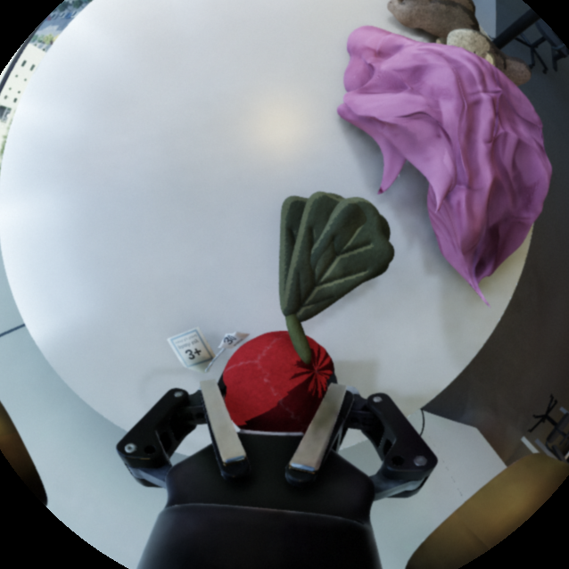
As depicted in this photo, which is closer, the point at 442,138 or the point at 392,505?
the point at 442,138

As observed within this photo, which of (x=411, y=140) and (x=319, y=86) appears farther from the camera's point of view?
(x=319, y=86)

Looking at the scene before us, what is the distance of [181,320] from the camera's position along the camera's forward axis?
22.1 cm

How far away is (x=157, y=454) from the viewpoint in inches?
2.99

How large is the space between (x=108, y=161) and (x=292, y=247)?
23.0 centimetres

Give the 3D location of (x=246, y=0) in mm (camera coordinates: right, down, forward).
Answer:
(-50, -326, 130)

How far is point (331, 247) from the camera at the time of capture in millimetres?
134

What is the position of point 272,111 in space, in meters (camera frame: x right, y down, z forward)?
(-0.012, -0.150, 0.170)

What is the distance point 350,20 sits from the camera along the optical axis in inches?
5.28

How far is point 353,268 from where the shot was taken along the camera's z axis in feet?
0.451

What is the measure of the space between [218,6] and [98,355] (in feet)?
1.530

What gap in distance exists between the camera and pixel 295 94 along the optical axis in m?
0.165

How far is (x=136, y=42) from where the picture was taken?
0.146 meters

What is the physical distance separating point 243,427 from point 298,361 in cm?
5.3

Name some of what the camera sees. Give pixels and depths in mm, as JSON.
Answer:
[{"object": "brown plush toy", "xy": [409, 19], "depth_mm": 111}, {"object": "pink cloth", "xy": [487, 181], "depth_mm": 106}]

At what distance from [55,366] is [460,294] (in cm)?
59.8

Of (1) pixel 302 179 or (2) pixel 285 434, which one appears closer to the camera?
(2) pixel 285 434

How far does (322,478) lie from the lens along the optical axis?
72 mm
